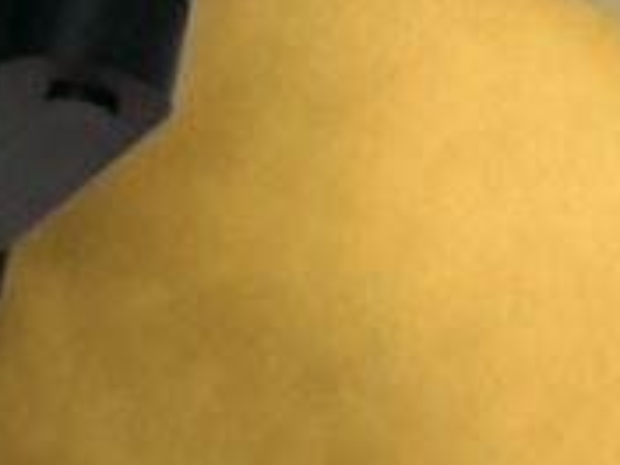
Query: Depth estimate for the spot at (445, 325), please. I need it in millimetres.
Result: 205 millimetres
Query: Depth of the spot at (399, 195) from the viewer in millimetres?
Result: 210 millimetres
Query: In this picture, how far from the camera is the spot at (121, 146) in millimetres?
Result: 123 millimetres
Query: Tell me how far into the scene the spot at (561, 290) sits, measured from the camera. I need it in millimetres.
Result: 205 millimetres
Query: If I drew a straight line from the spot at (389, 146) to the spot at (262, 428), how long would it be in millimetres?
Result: 41 millimetres
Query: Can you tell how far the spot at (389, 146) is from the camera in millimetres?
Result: 213 millimetres
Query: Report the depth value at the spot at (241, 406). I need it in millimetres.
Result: 204 millimetres
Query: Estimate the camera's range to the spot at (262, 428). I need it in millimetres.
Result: 203 millimetres
